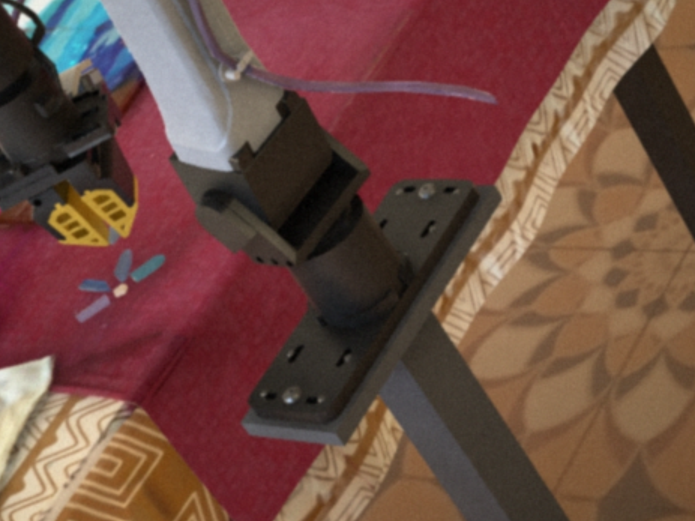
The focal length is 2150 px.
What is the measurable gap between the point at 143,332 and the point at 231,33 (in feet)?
1.012

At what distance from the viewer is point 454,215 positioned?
1.358 metres

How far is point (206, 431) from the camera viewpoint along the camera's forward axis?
4.781 feet

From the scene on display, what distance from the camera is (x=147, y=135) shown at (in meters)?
1.668

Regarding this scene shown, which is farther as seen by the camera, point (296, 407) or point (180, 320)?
point (180, 320)

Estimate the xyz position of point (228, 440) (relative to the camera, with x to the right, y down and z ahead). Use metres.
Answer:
(-0.081, 0.123, 1.473)

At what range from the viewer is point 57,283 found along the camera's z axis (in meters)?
1.573

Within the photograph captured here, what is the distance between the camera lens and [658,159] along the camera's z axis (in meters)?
2.026

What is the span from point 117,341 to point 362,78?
10.69 inches

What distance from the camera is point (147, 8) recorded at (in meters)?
1.185

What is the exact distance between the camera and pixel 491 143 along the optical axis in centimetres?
167.6

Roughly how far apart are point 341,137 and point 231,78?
337mm

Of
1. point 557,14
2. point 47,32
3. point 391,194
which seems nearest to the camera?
point 391,194

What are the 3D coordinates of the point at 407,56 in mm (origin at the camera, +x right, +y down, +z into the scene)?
(45, -153, 1605)

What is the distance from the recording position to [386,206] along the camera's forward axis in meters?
1.403

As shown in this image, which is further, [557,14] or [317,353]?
[557,14]

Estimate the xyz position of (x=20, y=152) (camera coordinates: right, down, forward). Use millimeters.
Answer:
(-216, -71, 1415)

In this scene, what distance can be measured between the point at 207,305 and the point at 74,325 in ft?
0.383

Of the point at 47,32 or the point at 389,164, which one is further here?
the point at 47,32

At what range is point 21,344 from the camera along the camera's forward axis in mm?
1535

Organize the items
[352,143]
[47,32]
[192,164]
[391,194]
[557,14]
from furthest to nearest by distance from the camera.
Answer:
1. [47,32]
2. [557,14]
3. [352,143]
4. [391,194]
5. [192,164]

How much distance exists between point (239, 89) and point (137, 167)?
1.357ft

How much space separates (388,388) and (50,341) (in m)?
0.276
